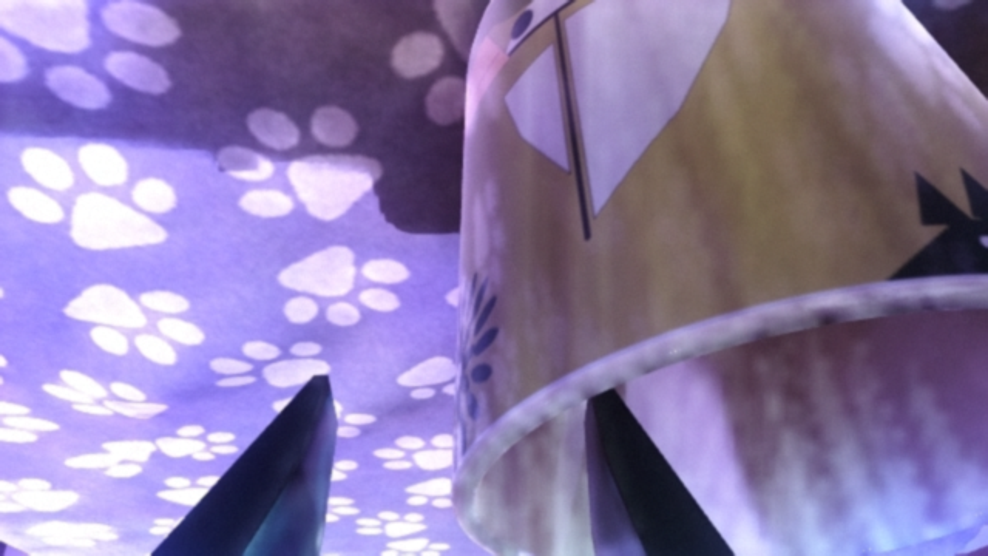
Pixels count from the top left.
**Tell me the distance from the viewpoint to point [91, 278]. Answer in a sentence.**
The distance from the camera to point [91, 278] is 19.0 cm.

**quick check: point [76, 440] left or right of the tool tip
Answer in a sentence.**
With the gripper as reference, point [76, 440] sits to the left.

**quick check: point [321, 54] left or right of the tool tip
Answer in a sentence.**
For alignment with point [321, 54], the direction of travel is left.

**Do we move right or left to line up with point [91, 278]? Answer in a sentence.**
In this image, point [91, 278] sits on the gripper's left.

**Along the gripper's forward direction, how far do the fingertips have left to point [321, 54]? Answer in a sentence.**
Ignoring sideways offset, point [321, 54] is ahead of the fingertips along the gripper's axis by 6.6 cm.

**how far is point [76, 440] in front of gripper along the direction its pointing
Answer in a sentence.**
Along where the gripper points, the separation between its tips and point [76, 440] is 9.8 cm.

